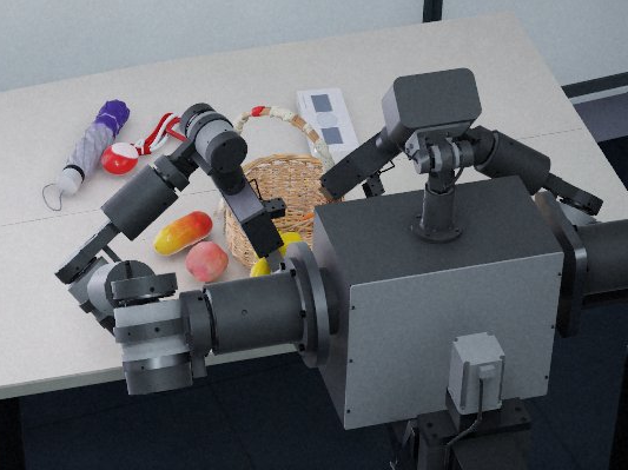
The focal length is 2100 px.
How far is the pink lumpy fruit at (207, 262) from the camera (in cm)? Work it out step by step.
Physical size ≈ 6.2 cm
Edge pixels: (192, 247), (220, 275)
Apparent size = √((220 - 192)² + (275 - 247)²) = 40 px
Depth = focal length · physical size / apparent size = 2100 · 6.2 / 40 = 325.5 cm
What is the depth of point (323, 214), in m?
2.757
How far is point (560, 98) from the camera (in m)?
3.758
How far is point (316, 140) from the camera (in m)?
3.263
